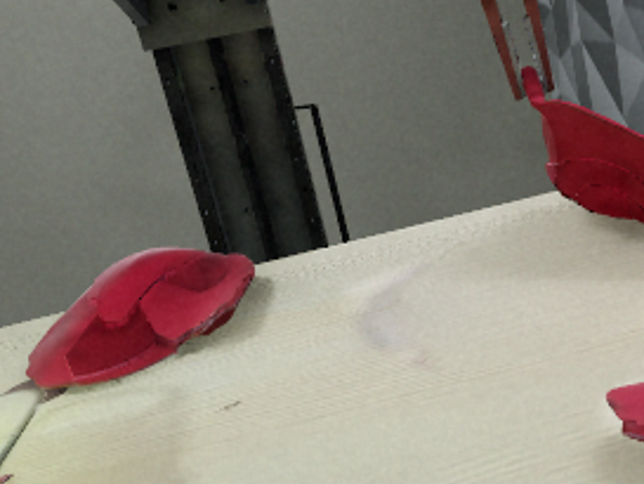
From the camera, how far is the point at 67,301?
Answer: The camera is 204.6 cm from the point at 67,301.
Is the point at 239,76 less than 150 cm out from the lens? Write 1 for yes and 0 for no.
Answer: 1
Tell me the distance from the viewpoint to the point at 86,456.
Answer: Approximately 36.9 cm.
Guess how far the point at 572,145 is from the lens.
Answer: Around 43.2 cm.
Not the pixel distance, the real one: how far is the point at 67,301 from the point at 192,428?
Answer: Looks like 175.8 cm.
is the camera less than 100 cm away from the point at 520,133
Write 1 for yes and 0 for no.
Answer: 0
